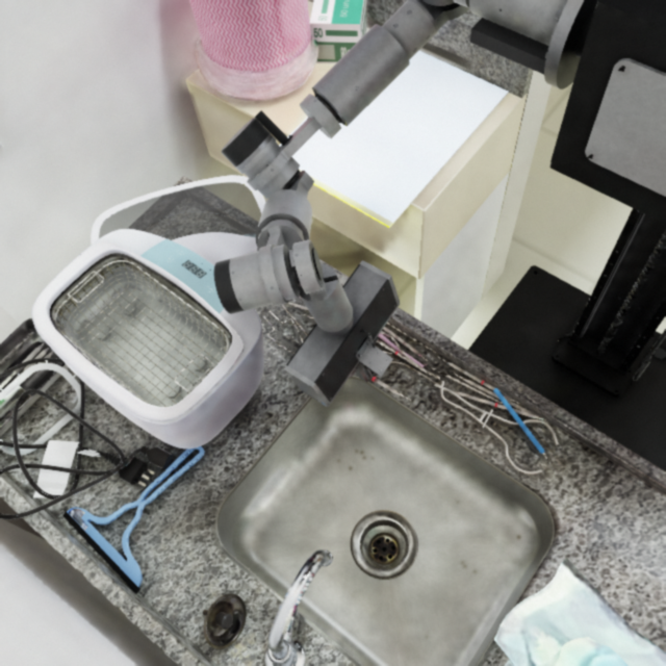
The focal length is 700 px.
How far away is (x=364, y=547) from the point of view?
3.473 ft

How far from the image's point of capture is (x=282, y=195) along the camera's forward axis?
0.83 meters

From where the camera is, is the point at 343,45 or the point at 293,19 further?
the point at 343,45

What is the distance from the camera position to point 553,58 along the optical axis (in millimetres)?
747

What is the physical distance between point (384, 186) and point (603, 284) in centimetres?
46.9

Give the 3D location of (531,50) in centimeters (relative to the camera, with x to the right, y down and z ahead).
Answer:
(23.0, -32.7, 81.6)

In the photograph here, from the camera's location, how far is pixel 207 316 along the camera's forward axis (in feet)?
3.05

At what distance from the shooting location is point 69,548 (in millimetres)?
877

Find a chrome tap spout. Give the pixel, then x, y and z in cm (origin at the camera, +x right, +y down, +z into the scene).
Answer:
(278,625), at (-5.4, 29.1, 70.0)

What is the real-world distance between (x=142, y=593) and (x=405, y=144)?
907 millimetres

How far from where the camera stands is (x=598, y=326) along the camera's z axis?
154.2 cm

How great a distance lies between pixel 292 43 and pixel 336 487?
0.84 metres

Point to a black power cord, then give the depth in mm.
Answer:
[88,472], 949 mm

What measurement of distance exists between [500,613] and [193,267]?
2.016 feet

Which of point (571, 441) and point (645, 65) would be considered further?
point (571, 441)

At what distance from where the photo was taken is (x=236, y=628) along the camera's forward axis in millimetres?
871

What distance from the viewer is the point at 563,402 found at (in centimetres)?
157.9

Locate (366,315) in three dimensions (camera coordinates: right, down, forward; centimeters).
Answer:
(3.9, -2.0, 81.5)

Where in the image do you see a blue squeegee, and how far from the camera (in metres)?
(94,539), 0.928 metres

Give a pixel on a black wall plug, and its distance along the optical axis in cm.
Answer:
[131, 474], 95.7 cm

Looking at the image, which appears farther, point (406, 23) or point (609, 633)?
point (406, 23)
